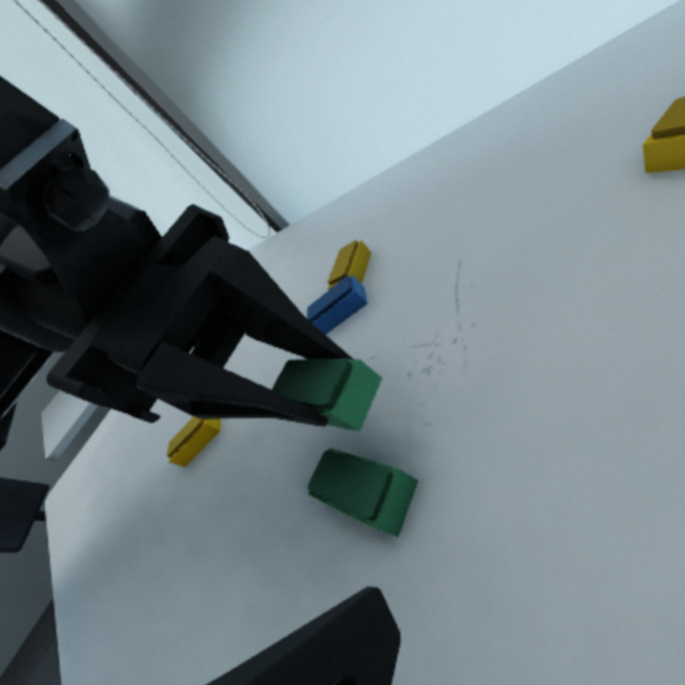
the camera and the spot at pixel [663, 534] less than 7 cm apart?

No.

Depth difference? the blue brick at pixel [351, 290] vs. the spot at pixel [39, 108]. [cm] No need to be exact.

About 22 cm.

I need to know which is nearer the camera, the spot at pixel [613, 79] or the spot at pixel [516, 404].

The spot at pixel [516, 404].

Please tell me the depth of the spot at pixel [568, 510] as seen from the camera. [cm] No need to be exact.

About 11 cm.

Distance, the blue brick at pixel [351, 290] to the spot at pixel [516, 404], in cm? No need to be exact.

About 20 cm.

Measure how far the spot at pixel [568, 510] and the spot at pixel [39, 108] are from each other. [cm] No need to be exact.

About 21 cm.

